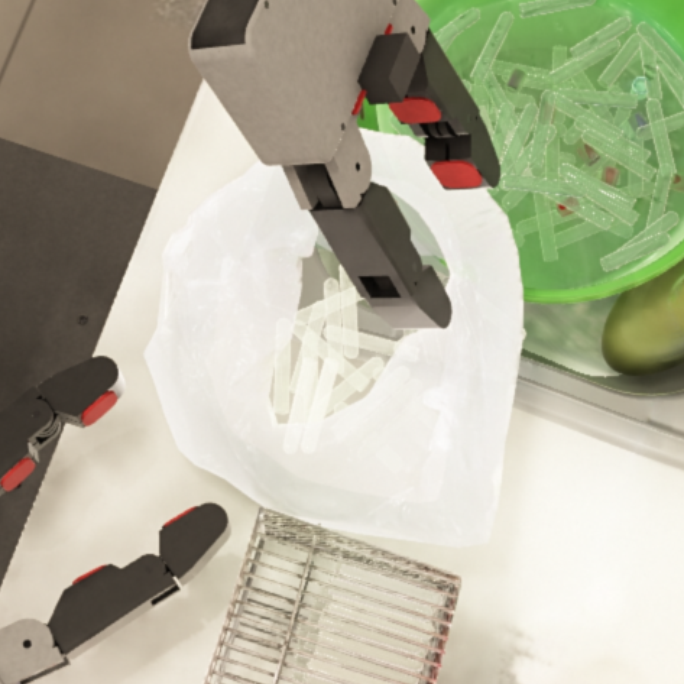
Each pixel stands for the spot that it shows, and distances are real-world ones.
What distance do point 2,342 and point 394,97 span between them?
2.877 feet

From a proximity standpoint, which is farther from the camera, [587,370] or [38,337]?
[38,337]

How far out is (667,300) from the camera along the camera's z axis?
57.47 inches

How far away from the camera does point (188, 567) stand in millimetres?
1228

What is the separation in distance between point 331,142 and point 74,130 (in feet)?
4.47

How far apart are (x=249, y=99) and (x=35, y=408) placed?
30.2 cm

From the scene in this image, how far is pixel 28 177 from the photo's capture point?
6.450ft

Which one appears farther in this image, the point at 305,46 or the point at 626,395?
the point at 626,395

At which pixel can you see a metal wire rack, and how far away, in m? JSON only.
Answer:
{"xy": [304, 538], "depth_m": 1.294}

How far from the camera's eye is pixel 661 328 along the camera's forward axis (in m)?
1.46

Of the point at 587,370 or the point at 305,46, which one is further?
the point at 587,370

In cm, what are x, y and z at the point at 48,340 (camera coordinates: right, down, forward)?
(-31.0, -0.2, 191.7)

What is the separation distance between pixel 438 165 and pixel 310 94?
22.2 cm

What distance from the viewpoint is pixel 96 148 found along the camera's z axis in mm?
2420

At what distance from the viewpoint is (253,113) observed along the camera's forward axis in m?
1.09

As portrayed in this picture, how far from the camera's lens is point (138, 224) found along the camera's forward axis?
6.399 feet

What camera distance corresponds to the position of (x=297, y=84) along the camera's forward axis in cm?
108.6

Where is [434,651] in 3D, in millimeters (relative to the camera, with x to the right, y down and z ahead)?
(61, 205, 1199)
